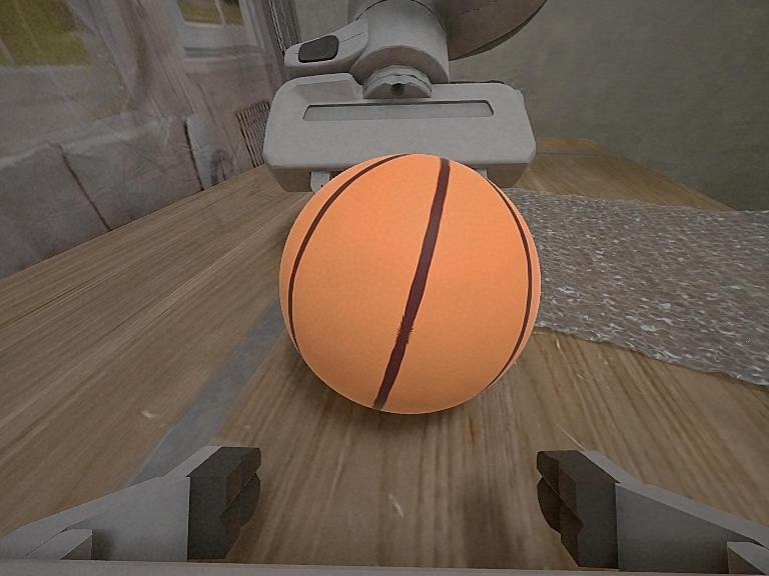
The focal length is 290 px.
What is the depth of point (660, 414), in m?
0.147
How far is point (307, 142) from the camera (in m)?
0.213
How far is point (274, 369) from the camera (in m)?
0.173
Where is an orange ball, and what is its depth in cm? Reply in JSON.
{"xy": [439, 255], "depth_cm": 8.4}
